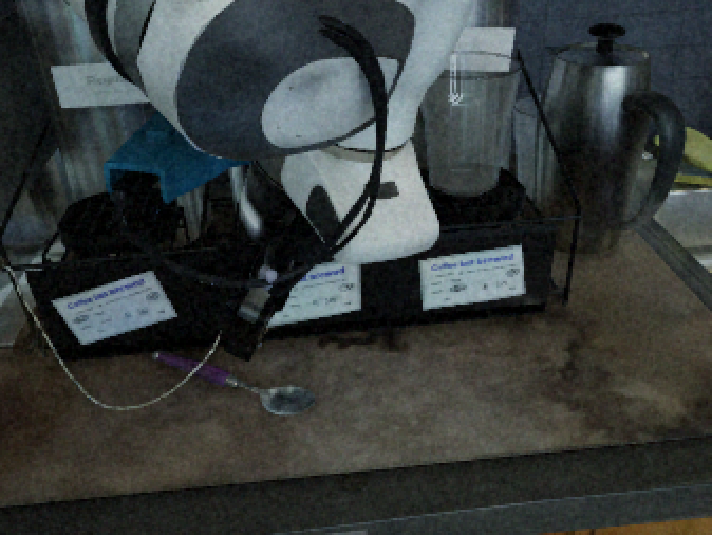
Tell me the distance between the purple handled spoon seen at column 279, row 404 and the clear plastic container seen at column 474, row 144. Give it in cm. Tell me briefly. roughly 28.4 cm
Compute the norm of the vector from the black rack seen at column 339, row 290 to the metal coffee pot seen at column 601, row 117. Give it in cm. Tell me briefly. Close to 30.7 cm.
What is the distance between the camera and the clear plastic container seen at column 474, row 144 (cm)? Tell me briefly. About 59.8 cm from the camera.
